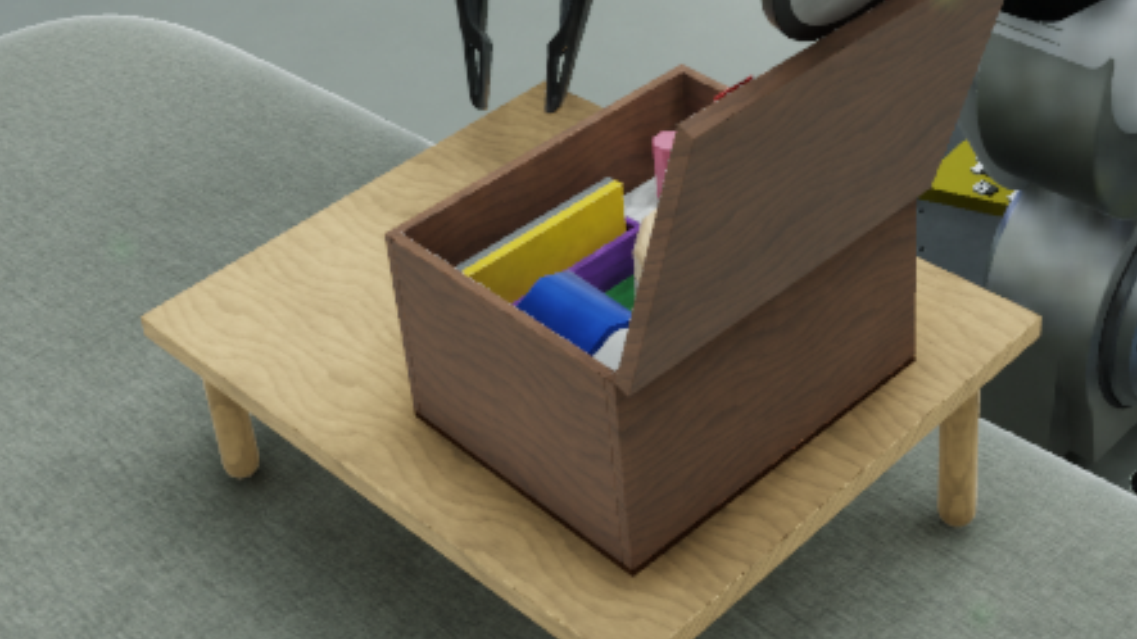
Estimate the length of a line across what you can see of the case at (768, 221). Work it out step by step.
Actual size ≈ 13.2 cm
Edge pixels: (678, 64), (868, 397)
Size in pixels = sqrt((868 - 678)^2 + (397 - 64)^2) = 383 px
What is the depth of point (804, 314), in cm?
59.1
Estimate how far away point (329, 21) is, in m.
1.799
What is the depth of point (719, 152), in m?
0.475
